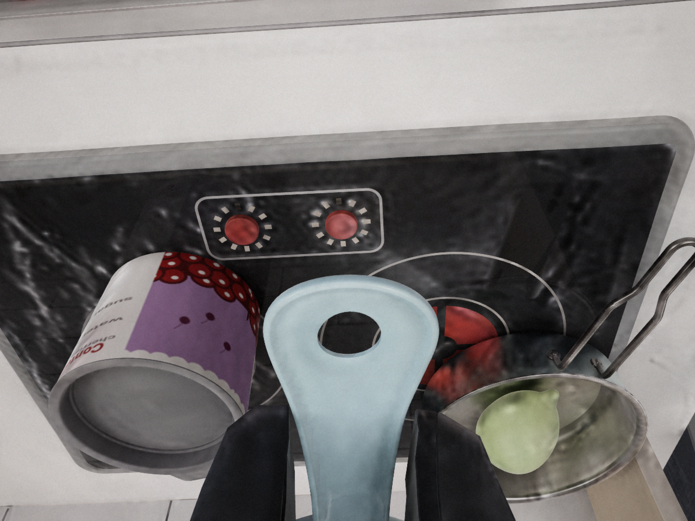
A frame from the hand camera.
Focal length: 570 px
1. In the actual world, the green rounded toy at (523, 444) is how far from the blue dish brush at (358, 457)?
0.157 m
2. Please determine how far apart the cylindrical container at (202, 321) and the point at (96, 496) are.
0.213 m
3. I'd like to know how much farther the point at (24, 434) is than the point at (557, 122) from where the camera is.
0.112 m
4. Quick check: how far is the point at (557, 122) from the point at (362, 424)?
0.129 m
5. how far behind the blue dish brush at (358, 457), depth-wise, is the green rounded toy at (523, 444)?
0.133 m
